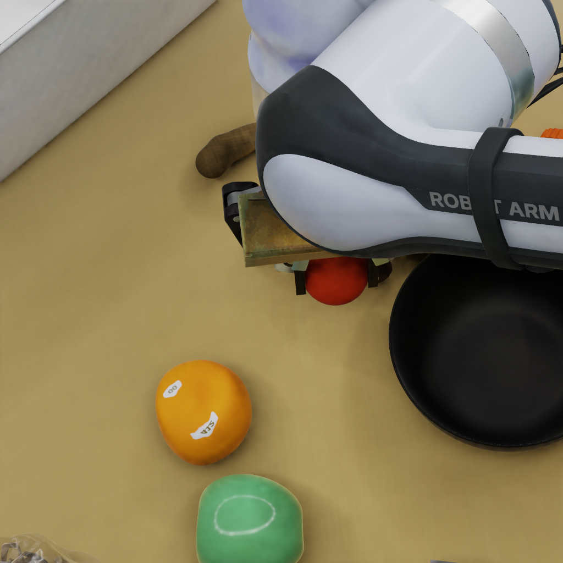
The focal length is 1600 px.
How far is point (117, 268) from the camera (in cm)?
126.2
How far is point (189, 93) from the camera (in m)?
1.323
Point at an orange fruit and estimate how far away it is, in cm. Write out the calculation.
Location: (198, 389)
Opposite edges: (180, 364), (226, 456)
Span in pixels = √((226 - 180)² + (456 - 364)²) = 103 px
True span ≈ 7.5 cm
Distance = focal length × true span / span in pixels = 1600 × 7.5 / 103 = 116.5 cm
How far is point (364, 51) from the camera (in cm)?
77.4
